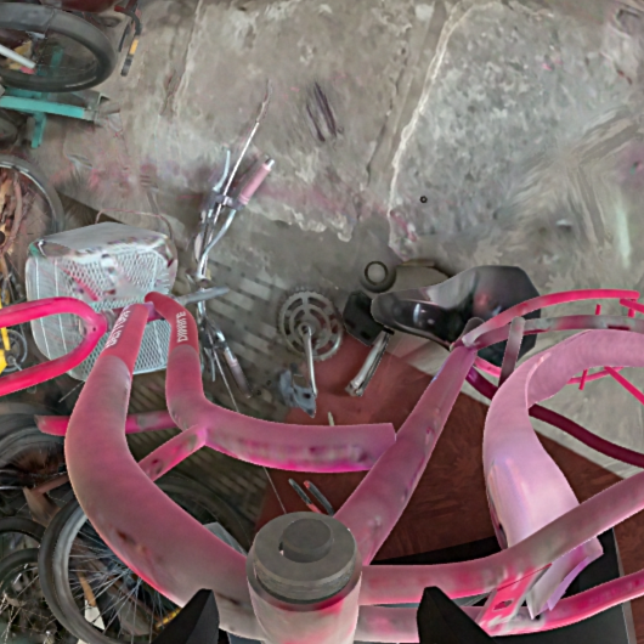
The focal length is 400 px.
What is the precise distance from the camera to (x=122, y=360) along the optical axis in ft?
1.086

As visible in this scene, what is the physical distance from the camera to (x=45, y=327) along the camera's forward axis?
0.580 m

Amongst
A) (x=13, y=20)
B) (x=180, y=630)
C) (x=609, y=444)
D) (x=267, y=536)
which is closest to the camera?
(x=180, y=630)

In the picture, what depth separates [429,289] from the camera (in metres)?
0.561

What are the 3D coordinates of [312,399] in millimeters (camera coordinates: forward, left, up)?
(746, 17, -147)

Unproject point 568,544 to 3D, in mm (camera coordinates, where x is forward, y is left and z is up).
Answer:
(110, -92, -81)

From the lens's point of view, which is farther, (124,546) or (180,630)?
(124,546)

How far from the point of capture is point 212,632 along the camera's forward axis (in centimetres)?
7.2

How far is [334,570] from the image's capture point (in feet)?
0.333

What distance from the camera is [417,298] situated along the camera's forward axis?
56.4 centimetres

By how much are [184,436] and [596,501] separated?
22.3cm

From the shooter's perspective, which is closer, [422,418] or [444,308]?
[422,418]

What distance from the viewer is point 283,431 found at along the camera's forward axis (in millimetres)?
229

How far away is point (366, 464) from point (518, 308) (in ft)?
0.863

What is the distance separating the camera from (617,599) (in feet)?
0.434

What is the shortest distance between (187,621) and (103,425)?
18.5cm

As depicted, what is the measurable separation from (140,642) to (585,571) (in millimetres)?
996
